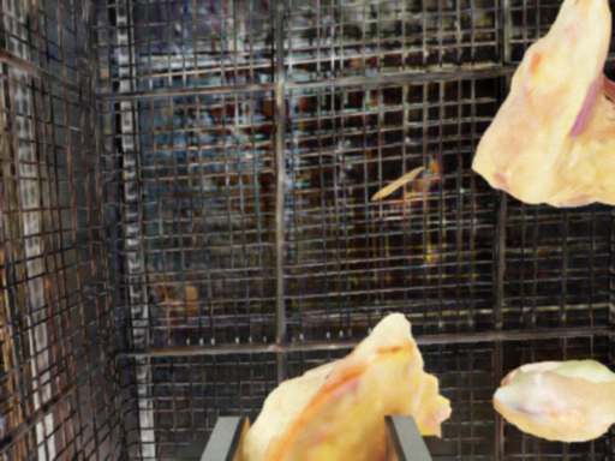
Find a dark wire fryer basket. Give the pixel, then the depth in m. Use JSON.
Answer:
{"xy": [94, 96], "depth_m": 0.260}

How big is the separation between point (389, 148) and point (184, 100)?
9.3 centimetres

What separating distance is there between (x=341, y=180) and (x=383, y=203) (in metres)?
0.022

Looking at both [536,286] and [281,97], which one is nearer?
[281,97]

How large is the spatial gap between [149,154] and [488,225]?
0.156m

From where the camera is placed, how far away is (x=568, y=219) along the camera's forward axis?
283 millimetres

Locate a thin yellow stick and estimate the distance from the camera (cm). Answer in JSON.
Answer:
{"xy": [413, 175], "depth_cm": 26.9}

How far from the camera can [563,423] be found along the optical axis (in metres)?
0.253

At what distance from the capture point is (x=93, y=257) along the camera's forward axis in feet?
0.834

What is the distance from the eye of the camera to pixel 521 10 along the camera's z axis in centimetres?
28.0

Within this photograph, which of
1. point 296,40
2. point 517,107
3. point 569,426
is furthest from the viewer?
point 296,40

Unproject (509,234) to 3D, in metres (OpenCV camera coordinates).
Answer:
(0.093, 0.002, 0.290)

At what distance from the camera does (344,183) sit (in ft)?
0.912

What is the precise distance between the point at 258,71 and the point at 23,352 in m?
0.152

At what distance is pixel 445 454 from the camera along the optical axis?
0.445 ft

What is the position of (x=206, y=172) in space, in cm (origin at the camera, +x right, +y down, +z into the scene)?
(-4.6, -2.6, 28.6)

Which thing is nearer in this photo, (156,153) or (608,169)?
(608,169)

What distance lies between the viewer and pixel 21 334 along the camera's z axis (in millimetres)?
201

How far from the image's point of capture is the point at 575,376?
26.3 centimetres
